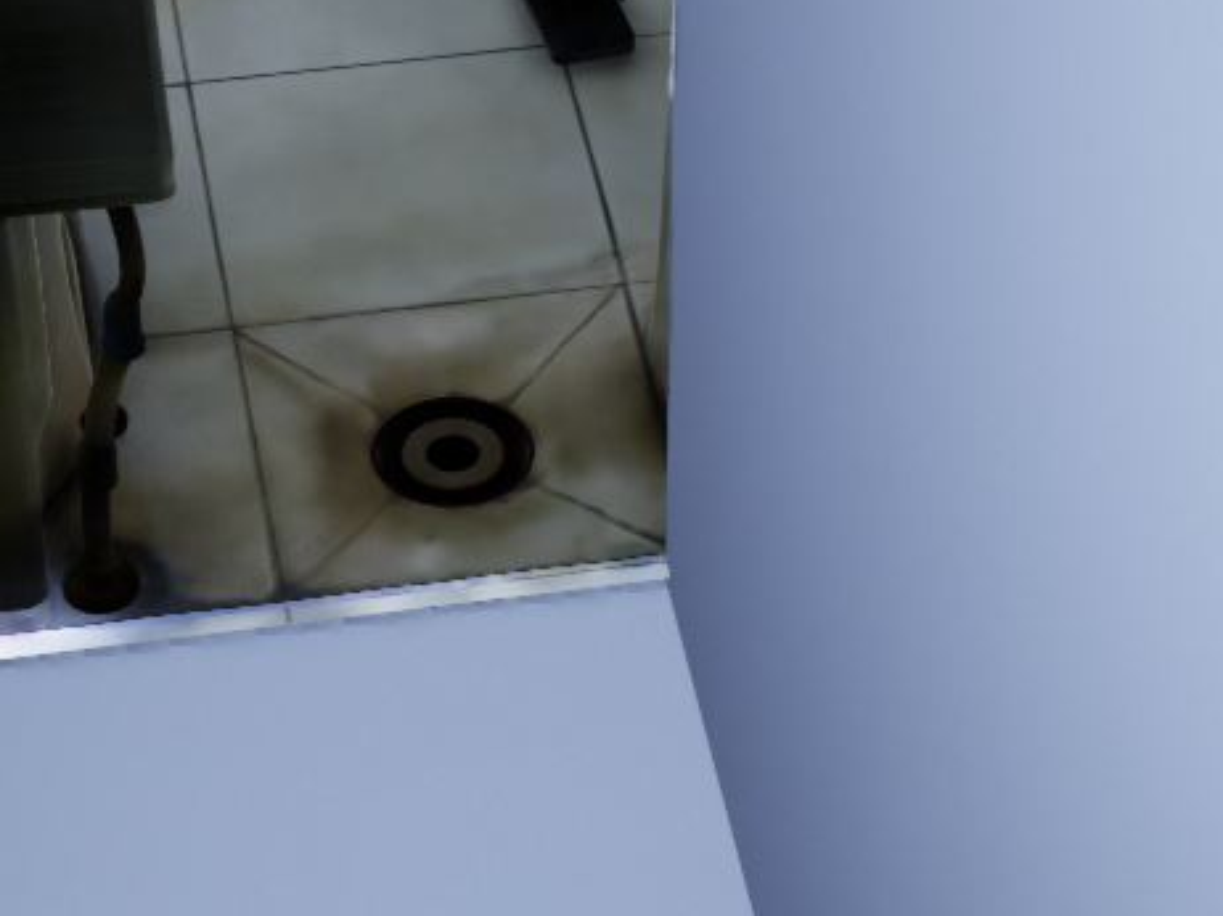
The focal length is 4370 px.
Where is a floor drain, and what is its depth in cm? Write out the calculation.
Location: (459, 475)
Edges: (370, 452), (534, 452)
Size in pixels = 534 − 370 = 164 px
True size ≈ 11.9 cm
Distance from the camera = focal length × true size ÷ size in pixels = 4370 × 11.9 ÷ 164 = 317.1 cm
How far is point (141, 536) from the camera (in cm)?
309.1
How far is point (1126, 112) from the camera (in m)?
1.680
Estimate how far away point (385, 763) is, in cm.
295.9
